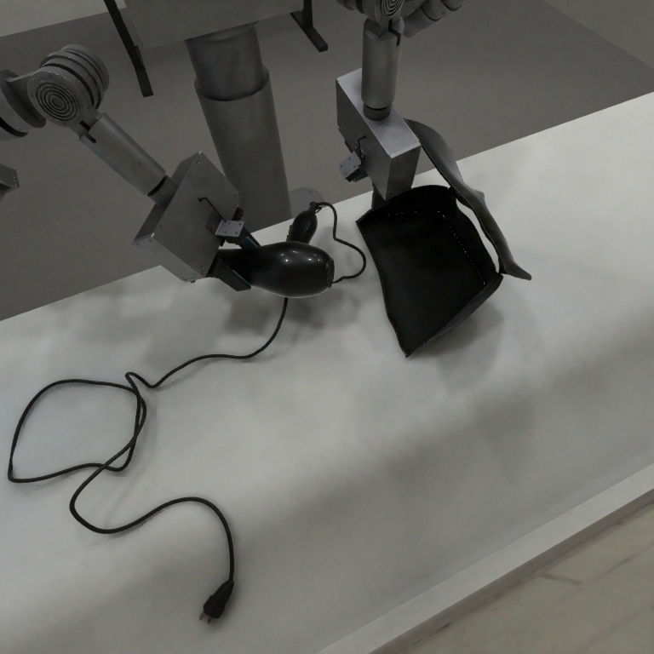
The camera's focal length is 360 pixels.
nearer item, the black hair dryer power cord @ (222, 593) vs the black bag @ (420, 284) - The black hair dryer power cord.
est. distance the black bag @ (420, 284) to the black hair dryer power cord @ (222, 593) - 52.9 cm.
farthest of the spot at (58, 503) and the spot at (212, 152) - The spot at (212, 152).
point-to-point distance the spot at (272, 576)–the spot at (625, 381) - 57.7 cm.
